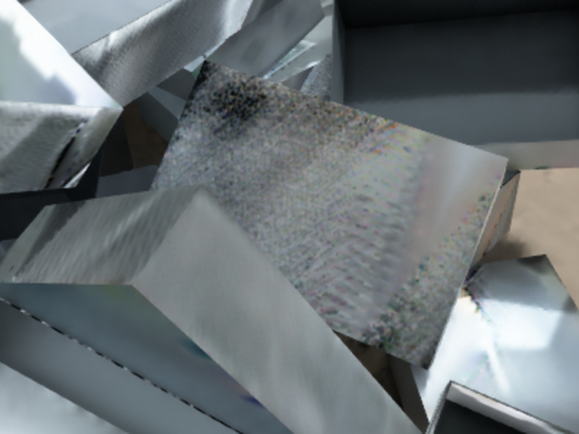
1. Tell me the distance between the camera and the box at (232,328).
About 26.3cm.
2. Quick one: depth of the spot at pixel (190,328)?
About 24.8cm.
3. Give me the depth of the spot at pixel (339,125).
About 39.4cm.
